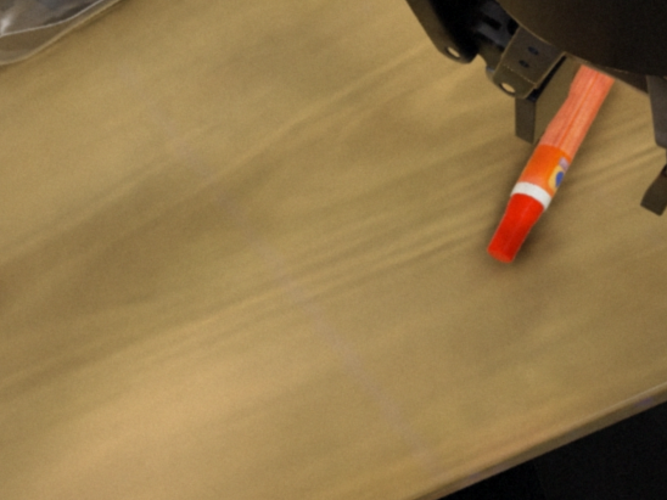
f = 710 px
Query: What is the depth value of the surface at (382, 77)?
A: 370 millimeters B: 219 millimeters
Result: A
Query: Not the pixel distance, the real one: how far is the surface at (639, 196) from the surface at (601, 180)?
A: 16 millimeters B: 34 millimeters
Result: A
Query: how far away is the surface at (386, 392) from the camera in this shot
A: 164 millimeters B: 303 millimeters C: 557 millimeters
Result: B
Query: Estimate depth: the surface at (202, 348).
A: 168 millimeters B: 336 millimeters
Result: B
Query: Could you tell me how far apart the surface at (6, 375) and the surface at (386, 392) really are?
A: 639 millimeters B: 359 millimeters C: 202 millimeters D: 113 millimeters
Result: C
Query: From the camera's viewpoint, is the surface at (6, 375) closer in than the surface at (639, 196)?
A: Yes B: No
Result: B
